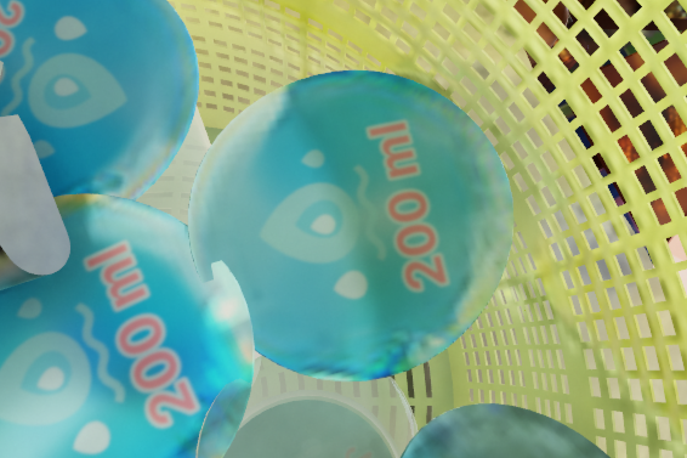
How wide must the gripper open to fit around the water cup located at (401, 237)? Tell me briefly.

The span of the water cup located at (401, 237) from edge to edge is 6.6 centimeters.

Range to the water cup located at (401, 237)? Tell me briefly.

The water cup located at (401, 237) has a depth from the camera of 11.3 centimeters.

